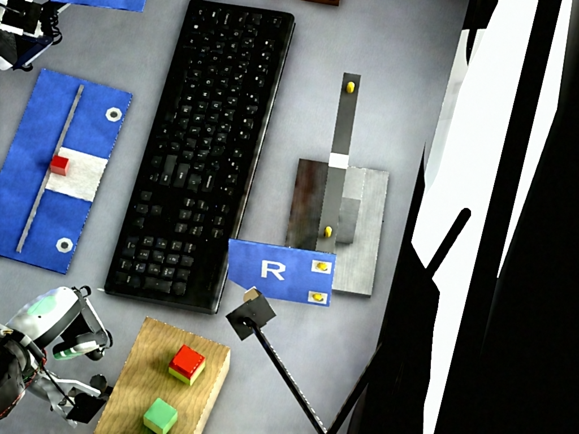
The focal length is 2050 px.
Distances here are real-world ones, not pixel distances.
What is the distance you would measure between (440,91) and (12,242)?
613 millimetres

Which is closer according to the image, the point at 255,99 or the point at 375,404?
the point at 375,404

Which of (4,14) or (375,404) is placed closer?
(375,404)

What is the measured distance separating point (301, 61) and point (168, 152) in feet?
0.776

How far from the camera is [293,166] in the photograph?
8.897ft

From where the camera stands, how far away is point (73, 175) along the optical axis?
2.681m

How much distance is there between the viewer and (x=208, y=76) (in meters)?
2.748

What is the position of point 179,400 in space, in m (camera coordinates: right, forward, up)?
(-0.134, 2.485, -0.223)

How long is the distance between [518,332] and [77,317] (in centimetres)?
119.4

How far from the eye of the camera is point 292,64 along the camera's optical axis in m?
2.780

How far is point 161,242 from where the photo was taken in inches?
103.33

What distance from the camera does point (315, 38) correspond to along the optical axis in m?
2.801

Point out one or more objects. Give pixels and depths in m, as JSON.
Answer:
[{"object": "blue rectangular panel", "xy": [57, 130], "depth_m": 2.712}, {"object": "grey metallic stand", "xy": [344, 221], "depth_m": 2.599}, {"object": "green cube block", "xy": [159, 414], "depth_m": 2.444}, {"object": "black computer keyboard", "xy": [181, 156], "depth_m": 2.681}]

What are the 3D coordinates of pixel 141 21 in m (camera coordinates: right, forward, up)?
(-0.202, 2.798, 0.267)

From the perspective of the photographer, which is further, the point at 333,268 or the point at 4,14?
the point at 4,14

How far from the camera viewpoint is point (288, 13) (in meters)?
2.775

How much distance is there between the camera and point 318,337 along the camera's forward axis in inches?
102.62

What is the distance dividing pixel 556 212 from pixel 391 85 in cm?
150.5
